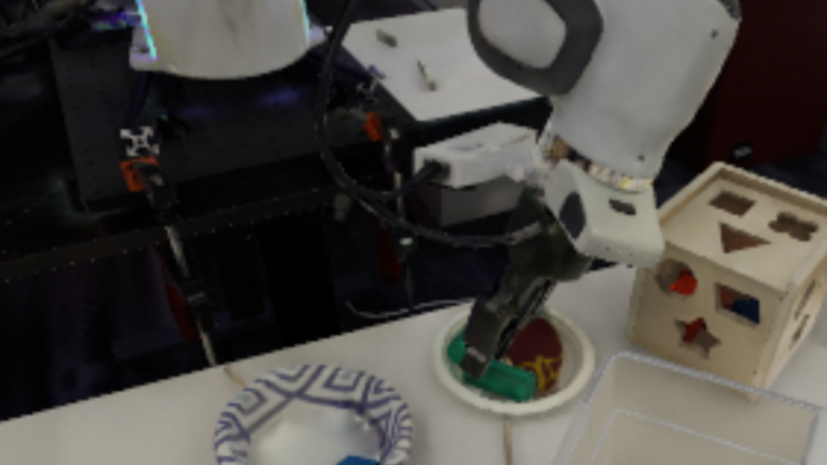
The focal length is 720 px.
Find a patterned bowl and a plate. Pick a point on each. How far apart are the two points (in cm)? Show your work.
Patterned bowl: pixel (275, 431), depth: about 59.9 cm
Plate: pixel (575, 375), depth: about 65.8 cm
Offset in the image plane: about 25.7 cm
Depth offset = 65.8 - 59.9 = 5.9 cm
Distance = sqrt(offset in the image plane^2 + depth offset^2) = sqrt(25.7^2 + 5.9^2) = 26.4 cm
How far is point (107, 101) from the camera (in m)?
0.726
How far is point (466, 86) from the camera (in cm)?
79.2
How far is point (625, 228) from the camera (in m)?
0.480
